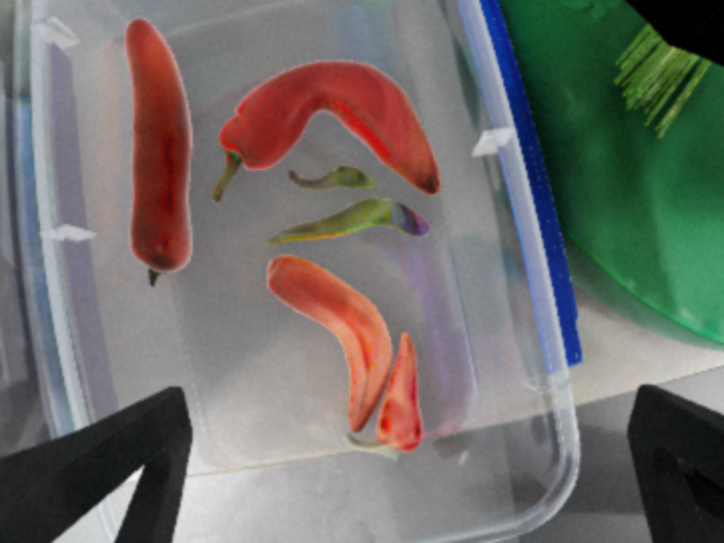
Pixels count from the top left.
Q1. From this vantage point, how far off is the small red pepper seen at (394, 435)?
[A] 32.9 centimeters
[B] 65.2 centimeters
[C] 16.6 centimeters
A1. [A]

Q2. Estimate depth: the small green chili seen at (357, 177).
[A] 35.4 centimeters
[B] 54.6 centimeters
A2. [A]

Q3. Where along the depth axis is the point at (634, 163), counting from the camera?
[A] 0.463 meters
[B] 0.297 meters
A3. [B]

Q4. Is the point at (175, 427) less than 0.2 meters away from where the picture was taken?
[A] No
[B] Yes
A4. [B]

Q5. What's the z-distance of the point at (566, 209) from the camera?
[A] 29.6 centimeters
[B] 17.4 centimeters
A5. [A]

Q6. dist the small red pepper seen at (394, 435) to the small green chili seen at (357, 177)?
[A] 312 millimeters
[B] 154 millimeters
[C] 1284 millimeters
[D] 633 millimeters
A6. [B]

